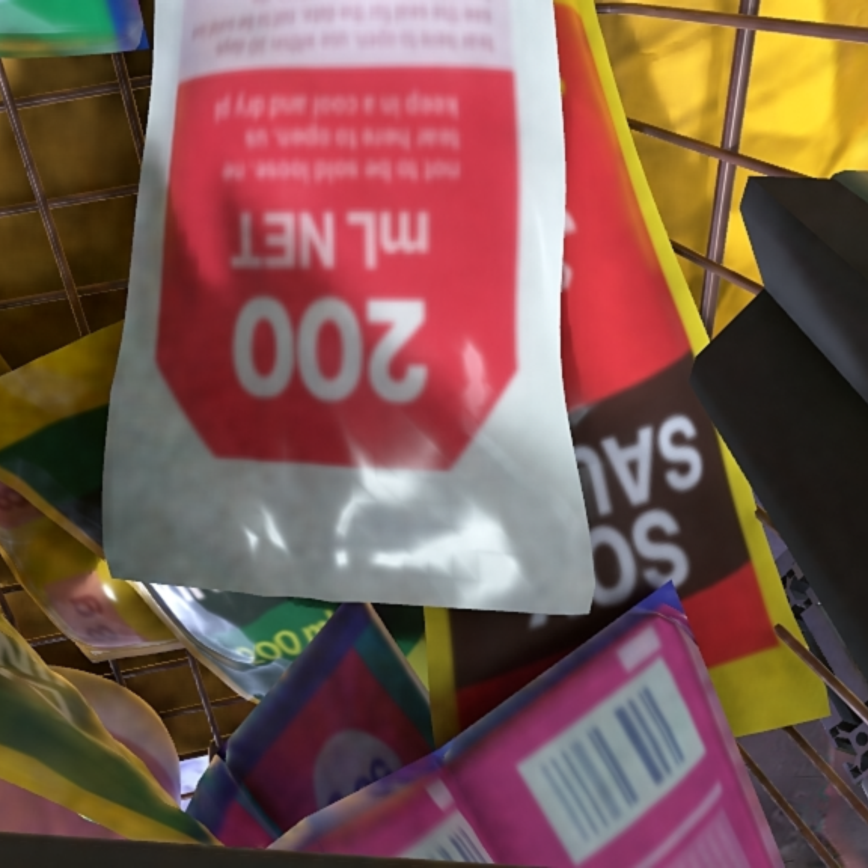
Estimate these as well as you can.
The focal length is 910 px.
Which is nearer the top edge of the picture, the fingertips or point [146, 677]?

The fingertips are nearer the top of the picture than point [146, 677].

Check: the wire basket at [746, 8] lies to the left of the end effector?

no

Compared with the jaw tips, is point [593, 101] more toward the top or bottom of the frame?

Point [593, 101] is nearer the top of the frame than the jaw tips.

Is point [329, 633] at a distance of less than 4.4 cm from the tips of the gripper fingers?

no

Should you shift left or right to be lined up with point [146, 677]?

Left, I think.

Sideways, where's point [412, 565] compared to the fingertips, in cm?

I'd say 1.3 cm to the right.

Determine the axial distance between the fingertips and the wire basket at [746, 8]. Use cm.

Still 6.5 cm.

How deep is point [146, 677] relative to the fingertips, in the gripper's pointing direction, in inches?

Estimated 3.6 in.

